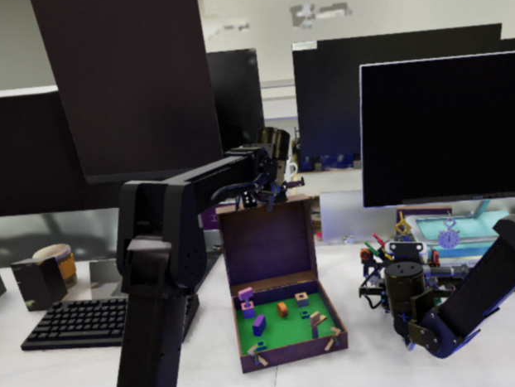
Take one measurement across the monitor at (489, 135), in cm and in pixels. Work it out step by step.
True size ~ 33.0 cm
Edges: (482, 53), (495, 199)
Size in pixels = sqrt((495 - 482)**2 + (199 - 53)**2) = 147 px
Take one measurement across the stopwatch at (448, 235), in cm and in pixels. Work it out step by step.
True size ~ 6.9 cm
Edges: (448, 217), (448, 249)
Size in pixels = 249 - 217 = 32 px
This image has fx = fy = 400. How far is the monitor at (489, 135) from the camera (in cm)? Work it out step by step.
Depth = focal length * true size / size in pixels = 400 * 33.0 / 147 = 89.8 cm
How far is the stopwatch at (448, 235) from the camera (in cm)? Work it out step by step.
Depth = focal length * true size / size in pixels = 400 * 6.9 / 32 = 86.2 cm
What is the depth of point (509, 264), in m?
0.460
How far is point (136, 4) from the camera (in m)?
0.860
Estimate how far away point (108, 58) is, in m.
0.905
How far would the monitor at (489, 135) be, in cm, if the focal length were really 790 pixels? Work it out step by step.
Depth = focal length * true size / size in pixels = 790 * 33.0 / 147 = 177.3 cm
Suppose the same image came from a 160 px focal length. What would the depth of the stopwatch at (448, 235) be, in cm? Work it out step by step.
Depth = focal length * true size / size in pixels = 160 * 6.9 / 32 = 34.5 cm
